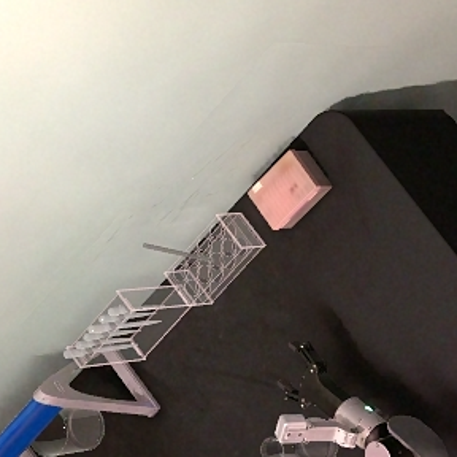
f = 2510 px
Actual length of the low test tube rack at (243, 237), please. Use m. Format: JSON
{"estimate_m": 0.17}
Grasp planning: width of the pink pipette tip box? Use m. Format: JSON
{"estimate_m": 0.13}
